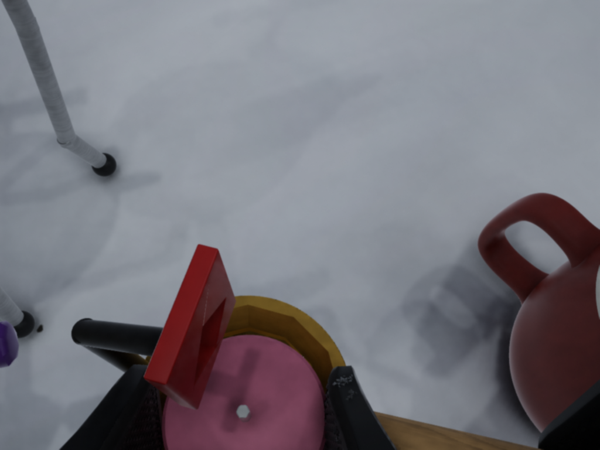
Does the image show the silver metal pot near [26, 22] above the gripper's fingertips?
Yes.
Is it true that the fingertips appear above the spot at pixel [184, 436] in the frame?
Yes.
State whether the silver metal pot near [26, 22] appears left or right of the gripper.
Looks like left.
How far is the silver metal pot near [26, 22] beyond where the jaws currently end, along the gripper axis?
About 13.8 centimeters along the axis.
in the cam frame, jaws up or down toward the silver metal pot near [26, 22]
The gripper should go up.
